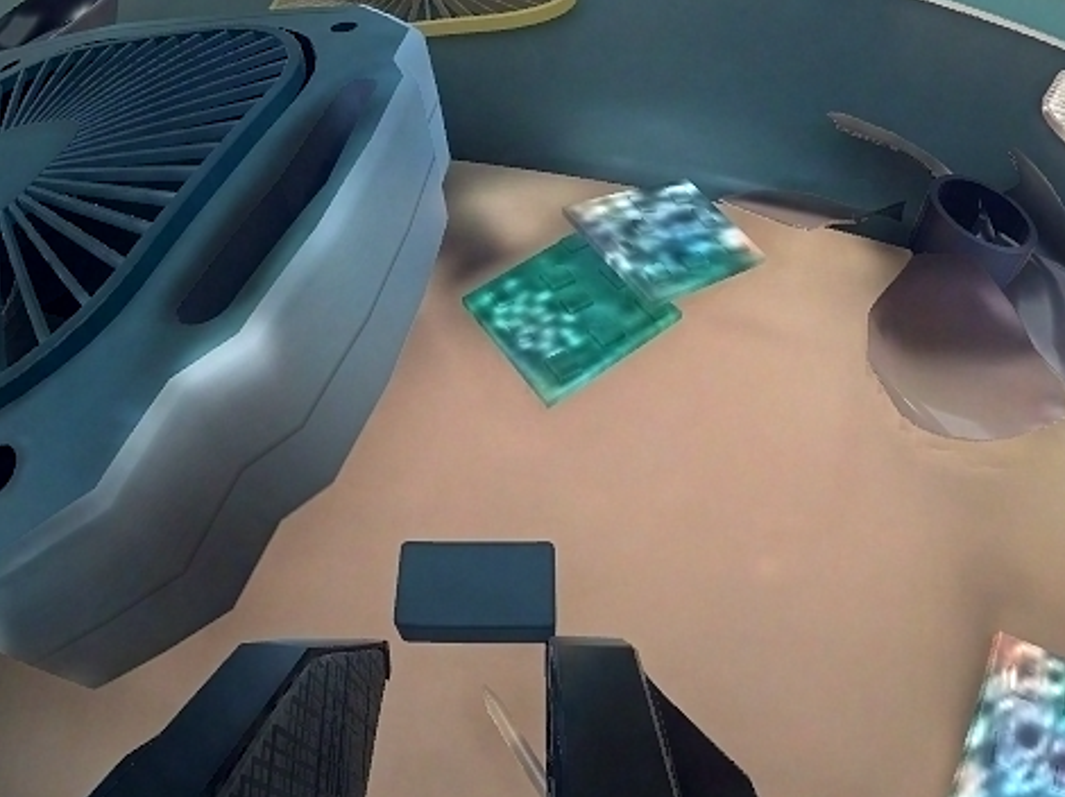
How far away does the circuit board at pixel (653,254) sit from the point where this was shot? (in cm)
17.4
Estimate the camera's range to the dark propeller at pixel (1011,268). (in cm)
16.2
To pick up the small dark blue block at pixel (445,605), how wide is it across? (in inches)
0.5
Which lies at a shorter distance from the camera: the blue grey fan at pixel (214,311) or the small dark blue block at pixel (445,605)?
small dark blue block
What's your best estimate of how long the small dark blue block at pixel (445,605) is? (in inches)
0.8
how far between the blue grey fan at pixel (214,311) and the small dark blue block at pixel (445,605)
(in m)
0.069
